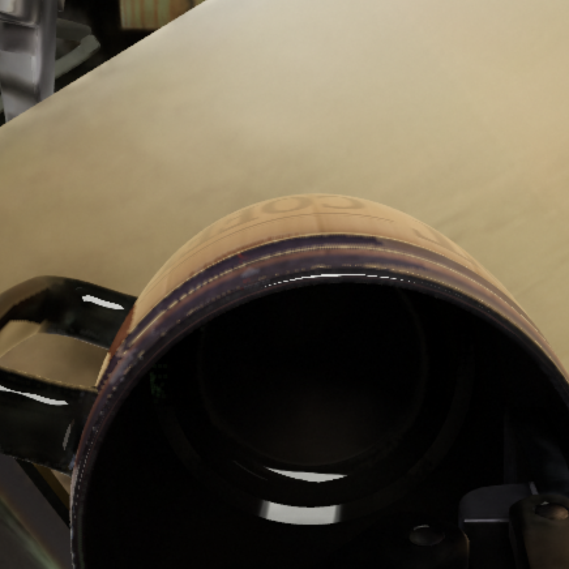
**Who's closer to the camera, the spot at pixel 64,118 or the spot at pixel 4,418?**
spot at pixel 4,418

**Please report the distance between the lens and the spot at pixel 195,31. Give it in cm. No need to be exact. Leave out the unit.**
25

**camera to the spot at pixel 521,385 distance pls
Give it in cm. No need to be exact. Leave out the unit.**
19

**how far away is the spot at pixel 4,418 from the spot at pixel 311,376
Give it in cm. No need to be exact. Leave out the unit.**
11

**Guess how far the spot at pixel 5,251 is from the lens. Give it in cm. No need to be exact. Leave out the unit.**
26

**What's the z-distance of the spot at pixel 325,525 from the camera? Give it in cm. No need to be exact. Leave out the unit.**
23

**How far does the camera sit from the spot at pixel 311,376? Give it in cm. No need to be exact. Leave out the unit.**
23

